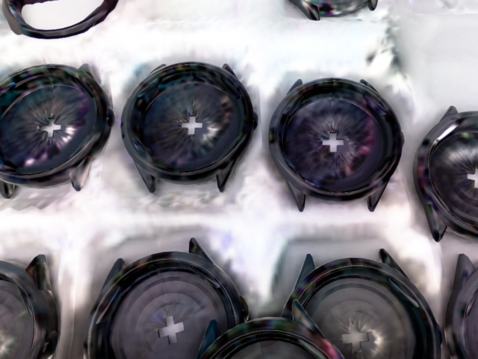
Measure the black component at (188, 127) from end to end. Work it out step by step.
Real size: about 4.7 cm
Opposite edges: (120, 128), (257, 126)
Apparent size = sqrt((257 - 120)^2 + (128 - 126)^2) = 137 px
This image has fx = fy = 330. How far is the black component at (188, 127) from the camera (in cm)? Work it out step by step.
Distance from the camera = focal length * real size / apparent size = 330 * 4.7 / 137 = 11.3 cm
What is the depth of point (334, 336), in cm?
10.0
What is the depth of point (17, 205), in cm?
11.0
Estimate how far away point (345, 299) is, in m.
0.103
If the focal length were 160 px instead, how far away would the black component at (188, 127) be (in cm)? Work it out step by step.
Distance from the camera = focal length * real size / apparent size = 160 * 4.7 / 137 = 5.5 cm
